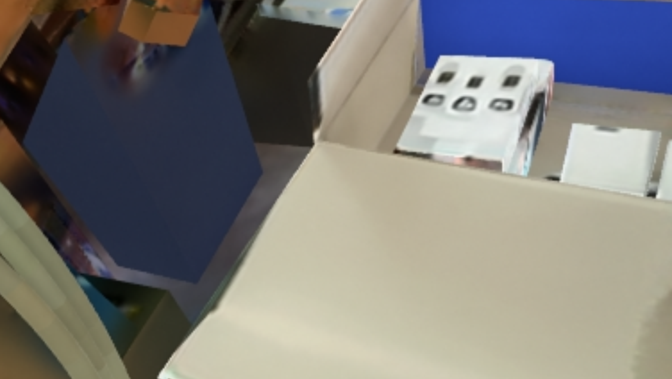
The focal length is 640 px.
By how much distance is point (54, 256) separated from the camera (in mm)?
472

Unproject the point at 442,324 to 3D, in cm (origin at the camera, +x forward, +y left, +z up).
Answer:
(16.3, -2.6, -3.4)

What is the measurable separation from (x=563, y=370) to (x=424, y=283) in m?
0.041

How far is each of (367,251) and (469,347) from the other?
43 mm

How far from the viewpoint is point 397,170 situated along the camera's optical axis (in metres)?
0.212

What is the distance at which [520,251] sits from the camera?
17.9cm

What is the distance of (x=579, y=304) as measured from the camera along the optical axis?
163mm

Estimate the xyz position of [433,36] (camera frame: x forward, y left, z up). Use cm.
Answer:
(29.8, -4.3, 6.9)

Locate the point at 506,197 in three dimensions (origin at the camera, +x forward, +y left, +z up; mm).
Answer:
(196, -49, -3)

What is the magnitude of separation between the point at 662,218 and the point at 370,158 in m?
0.086

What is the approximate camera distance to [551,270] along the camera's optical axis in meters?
0.172

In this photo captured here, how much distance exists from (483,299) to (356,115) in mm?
108

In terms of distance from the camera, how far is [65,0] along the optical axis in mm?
430

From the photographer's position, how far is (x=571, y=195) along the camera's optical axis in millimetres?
192

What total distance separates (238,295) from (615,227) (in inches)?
4.10

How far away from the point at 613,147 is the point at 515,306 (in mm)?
74

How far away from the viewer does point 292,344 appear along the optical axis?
165 millimetres

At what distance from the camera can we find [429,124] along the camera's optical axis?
24.2 cm
